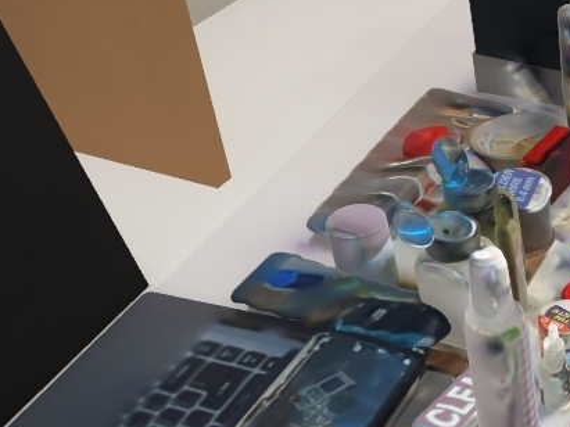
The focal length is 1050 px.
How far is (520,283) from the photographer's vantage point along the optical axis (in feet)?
2.385

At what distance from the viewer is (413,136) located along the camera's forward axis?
92.0 cm

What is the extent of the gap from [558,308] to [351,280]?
0.156 metres

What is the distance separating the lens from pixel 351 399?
26.25 inches

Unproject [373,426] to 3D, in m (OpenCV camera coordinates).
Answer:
(0.055, 0.130, 0.645)

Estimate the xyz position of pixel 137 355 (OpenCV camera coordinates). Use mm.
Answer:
(-107, 104, 777)

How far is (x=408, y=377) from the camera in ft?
2.215

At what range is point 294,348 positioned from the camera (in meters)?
0.745

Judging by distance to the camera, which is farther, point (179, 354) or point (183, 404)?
point (179, 354)

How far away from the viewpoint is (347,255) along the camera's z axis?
76.6 cm

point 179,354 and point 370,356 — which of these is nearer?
point 370,356

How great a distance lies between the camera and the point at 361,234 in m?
0.755

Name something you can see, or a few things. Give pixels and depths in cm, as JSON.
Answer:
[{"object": "pink plaid spray bottle", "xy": [504, 373], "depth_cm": 55.1}, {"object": "small bottle", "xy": [555, 369], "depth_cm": 64.1}, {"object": "dark flat slab", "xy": [340, 290], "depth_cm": 75.4}]

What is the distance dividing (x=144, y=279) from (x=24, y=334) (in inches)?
4.62

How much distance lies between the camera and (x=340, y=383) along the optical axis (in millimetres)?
681

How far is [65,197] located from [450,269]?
29.9 cm

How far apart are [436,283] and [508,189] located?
0.132m
